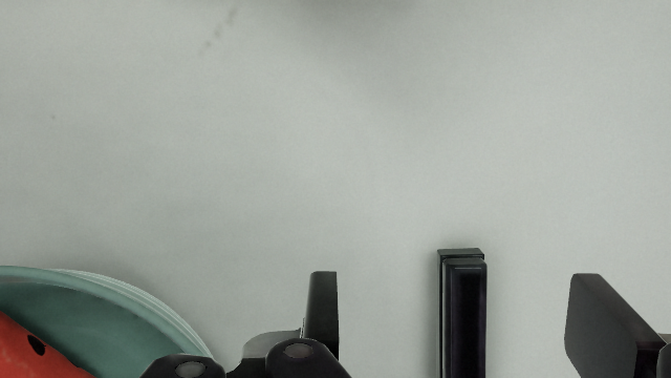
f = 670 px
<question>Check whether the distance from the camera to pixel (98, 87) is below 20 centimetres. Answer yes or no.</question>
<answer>no</answer>
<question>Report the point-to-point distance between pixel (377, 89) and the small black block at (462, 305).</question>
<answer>approx. 10.0 centimetres</answer>
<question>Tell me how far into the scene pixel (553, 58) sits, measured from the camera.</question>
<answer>approx. 29.0 centimetres</answer>
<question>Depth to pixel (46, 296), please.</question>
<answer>approx. 28.4 centimetres</answer>
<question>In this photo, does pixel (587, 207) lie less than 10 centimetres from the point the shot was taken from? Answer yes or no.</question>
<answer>no</answer>
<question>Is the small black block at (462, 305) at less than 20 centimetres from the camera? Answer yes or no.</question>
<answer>no</answer>
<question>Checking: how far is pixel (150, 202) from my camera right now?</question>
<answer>approx. 29.8 centimetres</answer>
